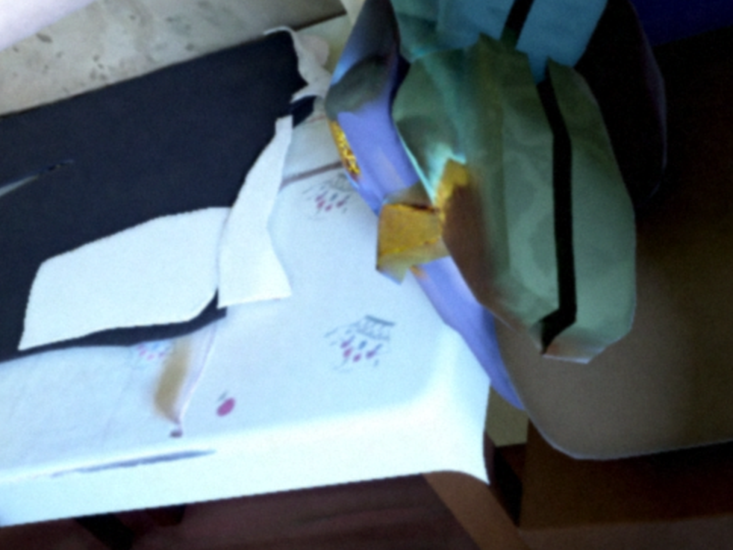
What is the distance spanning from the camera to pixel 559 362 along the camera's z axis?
713mm

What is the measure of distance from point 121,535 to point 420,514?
541mm

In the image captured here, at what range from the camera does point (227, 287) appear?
938 mm

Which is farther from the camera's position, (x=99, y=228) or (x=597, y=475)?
(x=99, y=228)

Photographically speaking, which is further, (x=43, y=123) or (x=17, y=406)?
(x=43, y=123)

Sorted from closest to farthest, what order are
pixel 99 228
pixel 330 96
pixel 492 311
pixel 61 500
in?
pixel 492 311 < pixel 330 96 < pixel 61 500 < pixel 99 228

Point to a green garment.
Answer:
(561, 229)

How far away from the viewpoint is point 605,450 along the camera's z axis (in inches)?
29.42

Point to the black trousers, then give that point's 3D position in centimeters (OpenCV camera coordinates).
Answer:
[159,187], at (-19.8, -8.4, 110.6)

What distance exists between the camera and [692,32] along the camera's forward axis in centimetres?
76.9

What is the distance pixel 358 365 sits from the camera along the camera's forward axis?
0.825m

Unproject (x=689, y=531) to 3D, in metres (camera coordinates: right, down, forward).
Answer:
(0.212, 0.168, 0.751)

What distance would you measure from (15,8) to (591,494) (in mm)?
512

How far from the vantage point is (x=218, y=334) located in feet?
3.036

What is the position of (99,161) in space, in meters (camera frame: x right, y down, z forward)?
(-0.277, -0.118, 1.196)

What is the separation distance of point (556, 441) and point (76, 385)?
16.64 inches

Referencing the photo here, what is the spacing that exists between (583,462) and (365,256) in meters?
0.233

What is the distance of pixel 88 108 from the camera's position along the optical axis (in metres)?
1.291

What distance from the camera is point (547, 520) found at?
787mm
